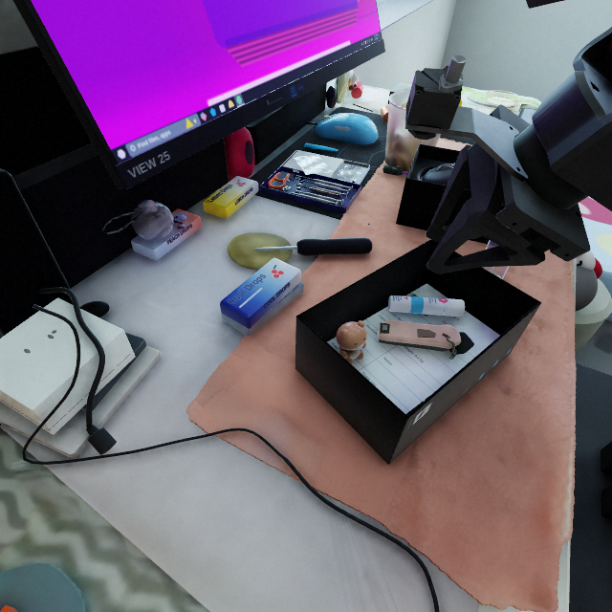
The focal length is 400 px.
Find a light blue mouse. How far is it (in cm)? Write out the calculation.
Pixel: (358, 123)
Edge pixels: (320, 121), (377, 133)
Span in the image = sqrt((377 - 320)**2 + (133 - 121)**2) = 58 px
Physical span ~ 10.7 cm
Distance = focal length * physical span / span in the image = 400 * 10.7 / 58 = 73.8 cm
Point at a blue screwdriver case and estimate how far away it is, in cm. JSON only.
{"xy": [285, 171], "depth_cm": 63.7}
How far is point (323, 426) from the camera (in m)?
0.332
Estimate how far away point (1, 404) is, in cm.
33.1
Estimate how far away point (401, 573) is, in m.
0.263
